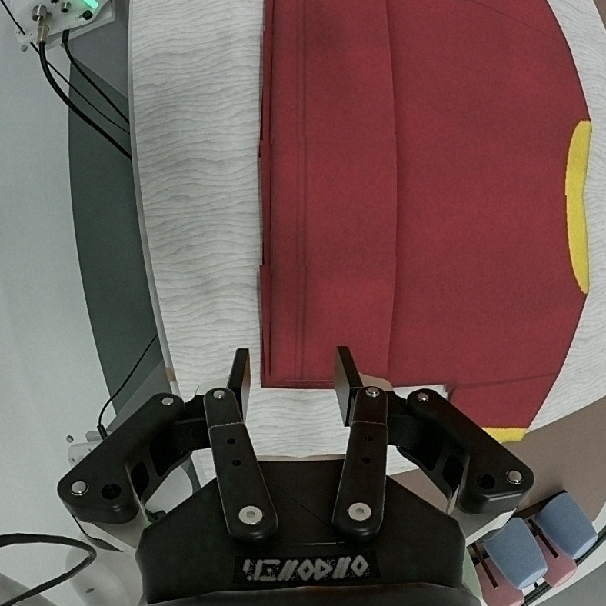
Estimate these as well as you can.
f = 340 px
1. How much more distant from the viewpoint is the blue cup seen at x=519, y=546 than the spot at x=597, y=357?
Roughly 104 millimetres farther from the camera.
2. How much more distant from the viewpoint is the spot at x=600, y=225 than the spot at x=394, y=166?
Roughly 29 millimetres farther from the camera.
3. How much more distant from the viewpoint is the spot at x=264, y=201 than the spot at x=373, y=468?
Roughly 103 millimetres farther from the camera.
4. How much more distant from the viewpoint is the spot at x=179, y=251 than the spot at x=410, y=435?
Roughly 78 millimetres farther from the camera.
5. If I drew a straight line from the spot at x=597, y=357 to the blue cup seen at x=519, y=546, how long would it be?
Straight line: 329 millimetres.
